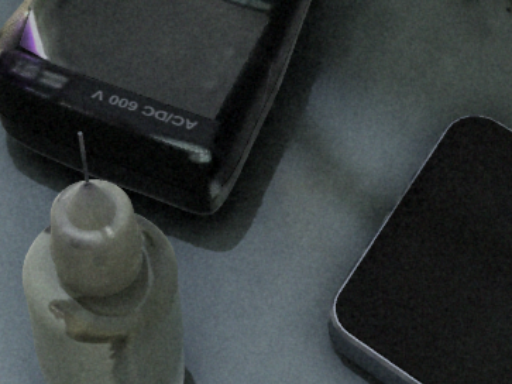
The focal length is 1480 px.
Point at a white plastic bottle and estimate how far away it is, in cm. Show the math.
Pixel: (126, 355)
Edges: (34, 339), (183, 319)
Size in pixels = sqrt((183 - 34)**2 + (339 - 319)**2) = 150 px
Real size ~ 3.0 cm
Distance = focal length * real size / size in pixels = 1480 * 3.0 / 150 = 29.6 cm
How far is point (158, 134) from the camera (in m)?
0.330
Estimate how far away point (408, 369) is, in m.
0.324
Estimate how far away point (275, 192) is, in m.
0.359
